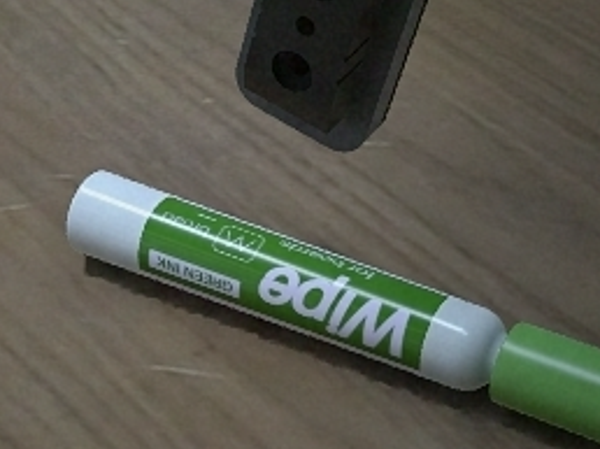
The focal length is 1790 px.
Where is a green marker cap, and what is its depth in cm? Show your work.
Pixel: (598, 382)
Endpoints: (560, 427), (588, 344)
Size in the image = √((588 - 560)² + (427 - 344)²) = 88 px
Actual size ≈ 1.6 cm
Distance from the camera = focal length × actual size / size in the image = 1790 × 1.6 / 88 = 32.5 cm
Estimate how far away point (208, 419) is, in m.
0.344
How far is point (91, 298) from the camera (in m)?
0.375
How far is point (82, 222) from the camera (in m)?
0.374
